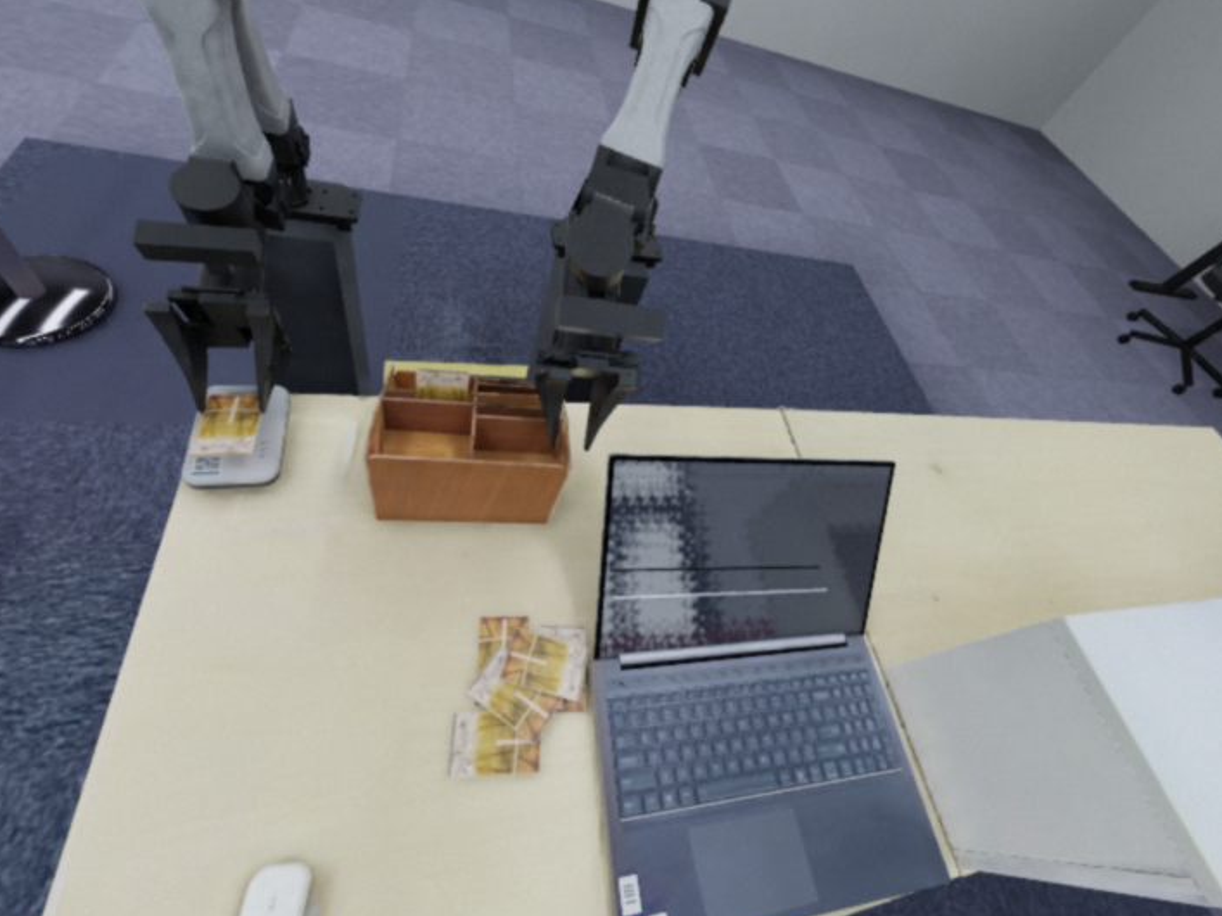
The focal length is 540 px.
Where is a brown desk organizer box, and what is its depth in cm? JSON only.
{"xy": [451, 439], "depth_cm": 61.7}
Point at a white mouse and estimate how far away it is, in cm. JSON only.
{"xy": [263, 908], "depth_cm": 40.1}
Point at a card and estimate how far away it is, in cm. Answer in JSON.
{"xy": [474, 750], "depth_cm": 51.3}
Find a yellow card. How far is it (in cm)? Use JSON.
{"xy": [218, 432], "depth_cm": 56.2}
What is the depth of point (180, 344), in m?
0.536
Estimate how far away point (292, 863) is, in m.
0.426
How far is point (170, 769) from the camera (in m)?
0.448
